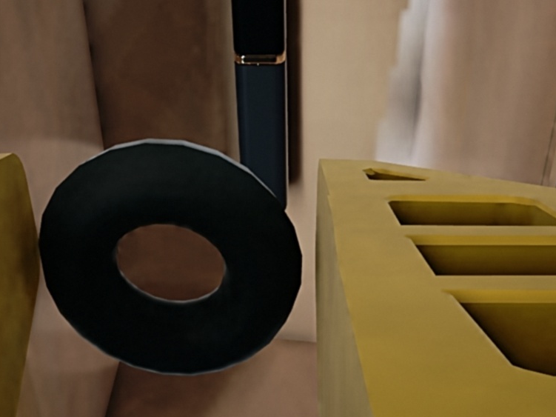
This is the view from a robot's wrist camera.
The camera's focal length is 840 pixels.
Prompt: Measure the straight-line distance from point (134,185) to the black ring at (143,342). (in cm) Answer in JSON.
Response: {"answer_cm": 1.9}

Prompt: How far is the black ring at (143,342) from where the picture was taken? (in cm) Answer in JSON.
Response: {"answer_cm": 8.7}

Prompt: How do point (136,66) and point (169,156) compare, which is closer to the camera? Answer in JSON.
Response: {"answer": "point (169,156)"}

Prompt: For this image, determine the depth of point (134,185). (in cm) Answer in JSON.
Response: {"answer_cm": 7.6}

